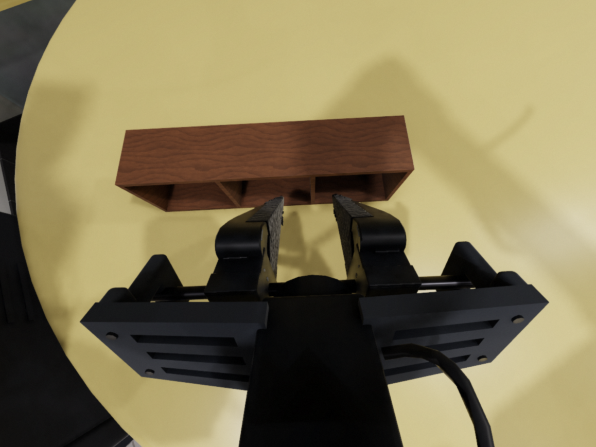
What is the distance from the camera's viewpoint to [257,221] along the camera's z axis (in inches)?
4.12

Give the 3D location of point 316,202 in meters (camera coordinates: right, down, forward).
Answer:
(0.020, -0.022, 0.247)

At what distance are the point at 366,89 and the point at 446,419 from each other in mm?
348

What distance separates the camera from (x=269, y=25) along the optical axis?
32.8 cm

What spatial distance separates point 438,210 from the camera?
0.240 m

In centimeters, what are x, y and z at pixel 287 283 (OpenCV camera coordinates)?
(-0.4, 2.3, 9.1)

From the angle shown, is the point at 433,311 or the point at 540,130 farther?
the point at 540,130

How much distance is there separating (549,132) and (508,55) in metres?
0.120

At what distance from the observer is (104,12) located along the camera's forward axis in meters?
0.353

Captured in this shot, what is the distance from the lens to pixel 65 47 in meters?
0.337

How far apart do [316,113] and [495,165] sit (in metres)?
0.212

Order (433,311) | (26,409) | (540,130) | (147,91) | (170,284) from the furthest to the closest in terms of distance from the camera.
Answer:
(147,91) > (540,130) > (26,409) > (170,284) > (433,311)

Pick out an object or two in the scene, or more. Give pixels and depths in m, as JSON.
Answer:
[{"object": "tea box", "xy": [208, 176], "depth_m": 0.191}]

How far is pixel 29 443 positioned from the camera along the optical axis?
0.710 feet

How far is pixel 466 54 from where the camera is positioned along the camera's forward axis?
29.5cm

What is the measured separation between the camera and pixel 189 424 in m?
0.203

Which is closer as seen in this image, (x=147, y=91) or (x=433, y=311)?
(x=433, y=311)

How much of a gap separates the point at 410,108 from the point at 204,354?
0.317 m
